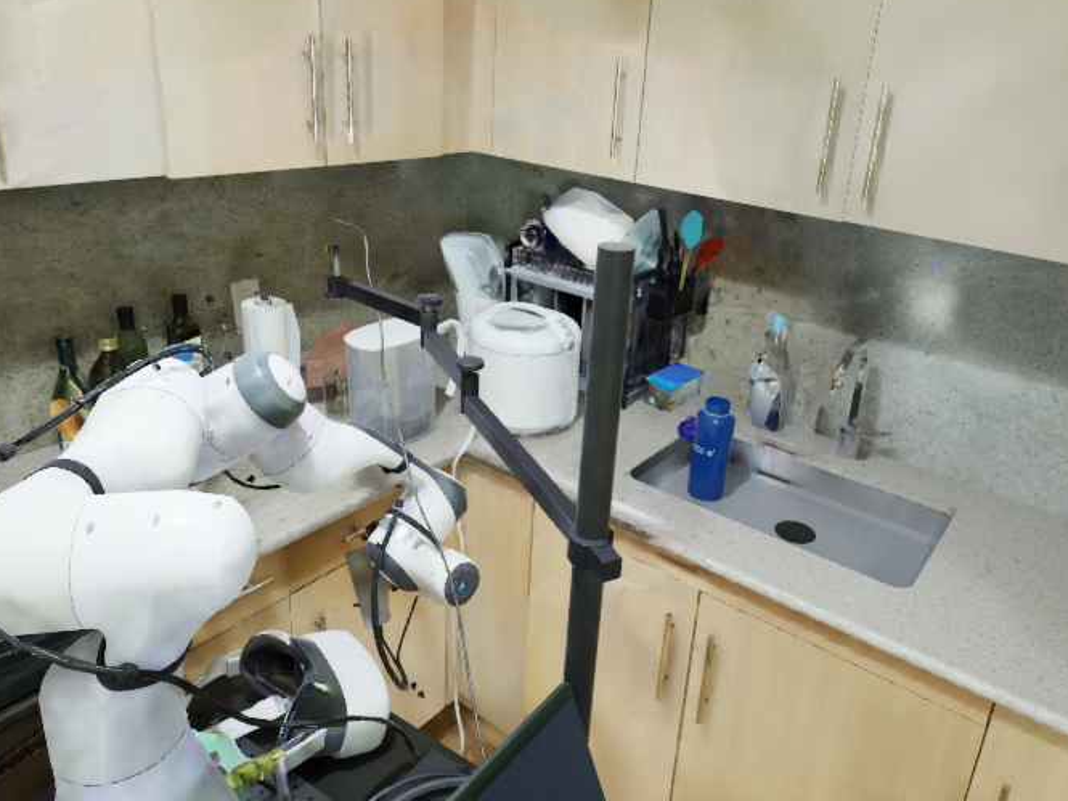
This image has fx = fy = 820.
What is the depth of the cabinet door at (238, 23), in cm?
153.2
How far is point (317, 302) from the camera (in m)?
2.134
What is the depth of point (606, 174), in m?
1.792
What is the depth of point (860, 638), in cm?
134.1
